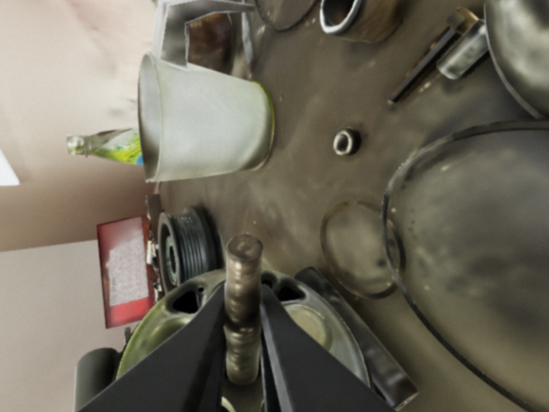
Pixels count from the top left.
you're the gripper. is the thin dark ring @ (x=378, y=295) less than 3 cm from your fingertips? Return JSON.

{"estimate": false}

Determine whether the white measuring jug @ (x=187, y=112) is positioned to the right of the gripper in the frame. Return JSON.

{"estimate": false}

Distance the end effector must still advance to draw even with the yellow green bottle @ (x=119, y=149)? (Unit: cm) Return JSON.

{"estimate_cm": 22.6}

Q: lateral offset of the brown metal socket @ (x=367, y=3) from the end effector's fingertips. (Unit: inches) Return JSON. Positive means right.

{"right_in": 1.9}

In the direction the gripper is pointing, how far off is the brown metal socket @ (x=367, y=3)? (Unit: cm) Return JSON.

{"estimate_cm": 4.1}

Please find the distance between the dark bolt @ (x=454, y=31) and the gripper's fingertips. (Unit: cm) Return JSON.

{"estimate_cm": 12.5}

